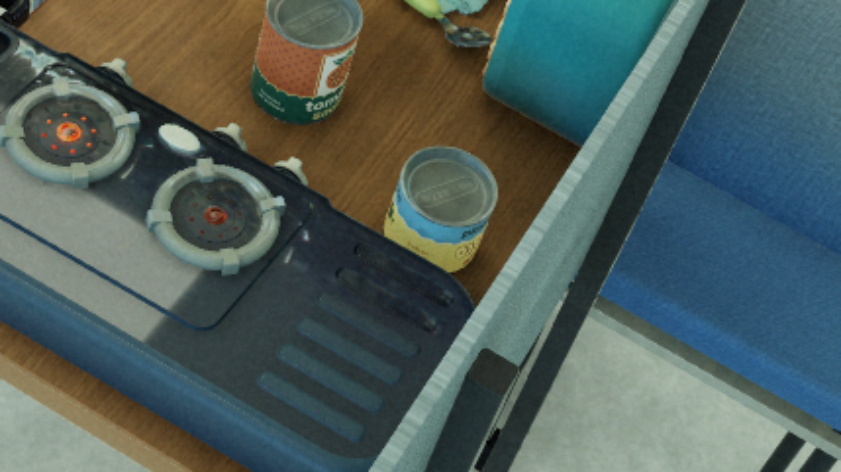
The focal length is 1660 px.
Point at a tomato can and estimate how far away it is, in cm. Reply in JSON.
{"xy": [293, 57], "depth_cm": 112.4}
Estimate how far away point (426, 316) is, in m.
1.033
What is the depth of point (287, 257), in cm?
103.9
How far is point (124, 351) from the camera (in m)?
0.970
